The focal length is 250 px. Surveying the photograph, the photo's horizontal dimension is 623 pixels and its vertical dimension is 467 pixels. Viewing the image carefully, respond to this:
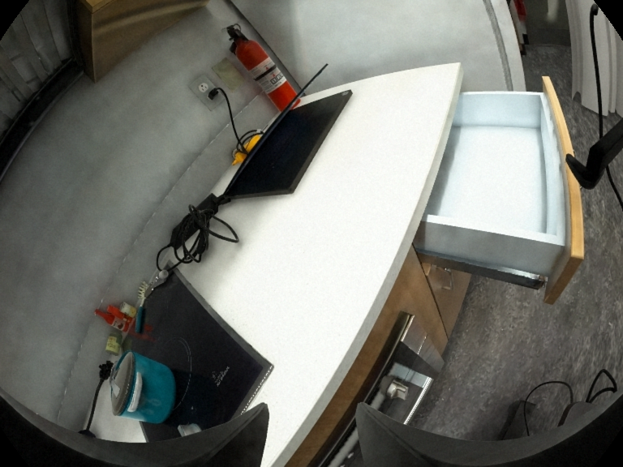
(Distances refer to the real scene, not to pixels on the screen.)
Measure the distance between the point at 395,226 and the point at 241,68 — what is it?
0.772 meters

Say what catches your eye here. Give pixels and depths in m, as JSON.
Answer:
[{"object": "red fire extinguisher", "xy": [249, 60], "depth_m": 0.635}, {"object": "grey pot lid", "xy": [121, 377], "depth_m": 0.255}, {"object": "open black laptop", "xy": [268, 170], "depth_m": 0.525}]

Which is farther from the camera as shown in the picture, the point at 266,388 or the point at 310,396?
the point at 266,388

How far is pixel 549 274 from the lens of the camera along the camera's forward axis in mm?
250

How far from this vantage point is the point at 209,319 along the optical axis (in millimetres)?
365

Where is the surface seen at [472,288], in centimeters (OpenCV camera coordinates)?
(70.9, 24.1, 93.8)

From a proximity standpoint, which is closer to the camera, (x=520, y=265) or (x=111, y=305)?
(x=520, y=265)

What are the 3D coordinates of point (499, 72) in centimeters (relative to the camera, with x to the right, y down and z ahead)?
(47.6, -40.8, 42.1)

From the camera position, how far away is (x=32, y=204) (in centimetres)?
35.2

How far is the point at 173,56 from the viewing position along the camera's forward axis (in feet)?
1.781

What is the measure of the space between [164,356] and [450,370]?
983 millimetres

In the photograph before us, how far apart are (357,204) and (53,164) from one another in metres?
0.733

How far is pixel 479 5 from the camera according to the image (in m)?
0.305

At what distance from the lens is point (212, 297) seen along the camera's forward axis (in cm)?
40.2

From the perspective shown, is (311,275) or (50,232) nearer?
(311,275)

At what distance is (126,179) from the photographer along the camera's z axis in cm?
54.3

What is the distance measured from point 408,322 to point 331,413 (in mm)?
173

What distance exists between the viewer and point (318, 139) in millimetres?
489
